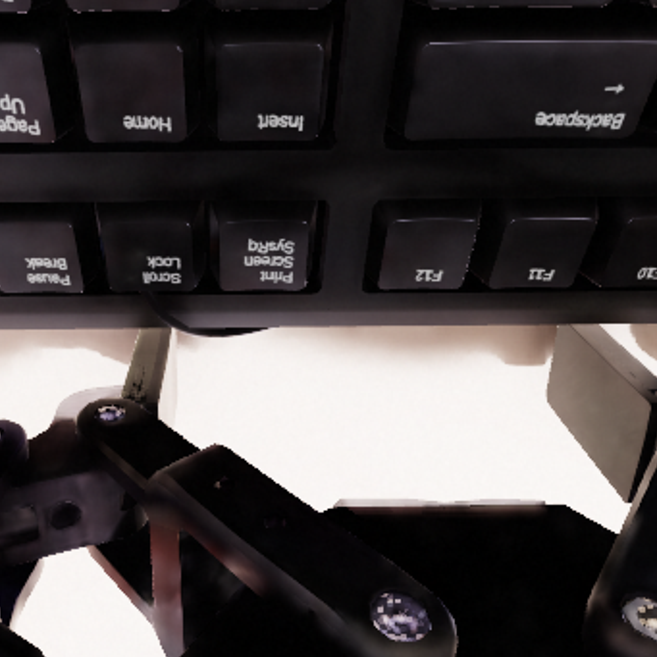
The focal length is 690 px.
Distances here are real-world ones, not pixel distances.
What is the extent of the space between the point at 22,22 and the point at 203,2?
0.025 m

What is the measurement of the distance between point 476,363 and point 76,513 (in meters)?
0.104

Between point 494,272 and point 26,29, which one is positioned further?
point 494,272

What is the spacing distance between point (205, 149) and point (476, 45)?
1.61 inches

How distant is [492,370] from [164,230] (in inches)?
3.96

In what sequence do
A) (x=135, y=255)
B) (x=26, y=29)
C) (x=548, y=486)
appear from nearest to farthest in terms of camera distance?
(x=26, y=29)
(x=135, y=255)
(x=548, y=486)

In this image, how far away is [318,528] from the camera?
8.5cm

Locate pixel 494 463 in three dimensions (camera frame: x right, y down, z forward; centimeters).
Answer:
(4.5, 3.7, 20.9)

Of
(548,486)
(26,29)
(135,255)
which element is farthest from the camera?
(548,486)

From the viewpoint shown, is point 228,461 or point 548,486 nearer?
point 228,461

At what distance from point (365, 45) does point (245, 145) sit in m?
0.023

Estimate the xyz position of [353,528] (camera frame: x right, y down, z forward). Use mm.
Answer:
(3, 26, 95)

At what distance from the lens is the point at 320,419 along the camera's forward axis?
0.187 meters

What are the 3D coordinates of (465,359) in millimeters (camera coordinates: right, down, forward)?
(32, 7, 176)

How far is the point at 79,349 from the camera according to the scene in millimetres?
159

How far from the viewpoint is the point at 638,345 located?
0.586 feet

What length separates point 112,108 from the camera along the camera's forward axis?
3.65 inches

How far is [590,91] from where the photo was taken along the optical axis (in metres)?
0.101

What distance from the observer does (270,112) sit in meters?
0.097

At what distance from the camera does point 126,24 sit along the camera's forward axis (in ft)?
0.288

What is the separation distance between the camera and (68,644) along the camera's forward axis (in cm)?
27.4
